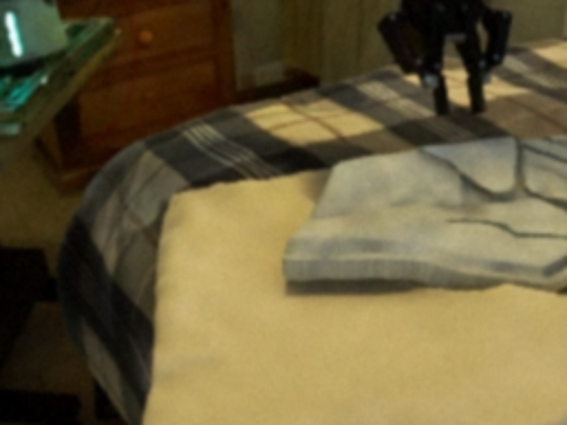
<question>Quick one: depth of point (140,353)?
a) 57.4 in b) 30.8 in</question>
<answer>b</answer>
<question>how far is it the towel @ (484,243) to point (336,131)
a) 34.0 in b) 18.7 in</question>
<answer>b</answer>
<question>What distance is there between point (140,353) and the cream pillow @ (241,371)?
a) 15.9 in b) 25.5 in</question>
<answer>a</answer>
<question>Tell me if the towel @ (484,243) is nearer to the camera than 37 in.
a) Yes b) No</question>
<answer>a</answer>
<question>How far is point (396,419) from point (332,267)?
a) 3.1 in b) 4.4 in c) 6.3 in d) 9.1 in</question>
<answer>c</answer>
